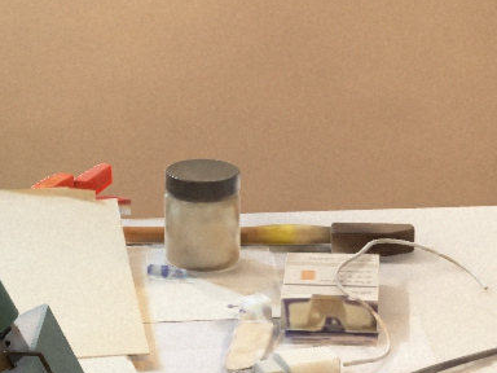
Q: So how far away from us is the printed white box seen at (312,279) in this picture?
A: About 1.69 meters.
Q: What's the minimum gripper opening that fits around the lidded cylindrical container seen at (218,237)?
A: Maybe 0.07 meters.
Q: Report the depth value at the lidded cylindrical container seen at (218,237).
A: That's 1.76 meters.
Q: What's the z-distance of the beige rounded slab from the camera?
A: Depth: 1.60 meters.
